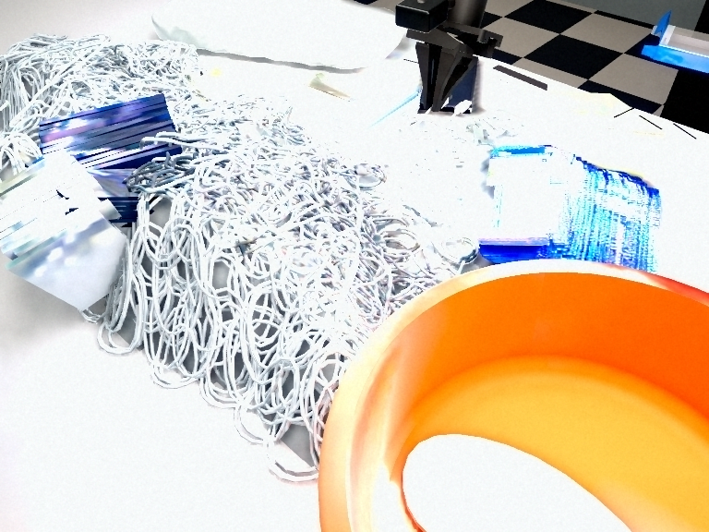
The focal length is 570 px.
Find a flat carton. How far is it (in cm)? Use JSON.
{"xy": [517, 179], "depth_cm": 66.8}
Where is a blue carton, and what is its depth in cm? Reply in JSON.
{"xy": [599, 217], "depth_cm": 61.7}
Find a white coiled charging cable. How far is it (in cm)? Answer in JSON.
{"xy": [435, 130], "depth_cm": 66.2}
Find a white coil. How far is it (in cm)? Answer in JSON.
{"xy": [393, 229], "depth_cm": 63.0}
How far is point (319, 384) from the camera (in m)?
0.448
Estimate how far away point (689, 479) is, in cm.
42.7
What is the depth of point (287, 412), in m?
0.457
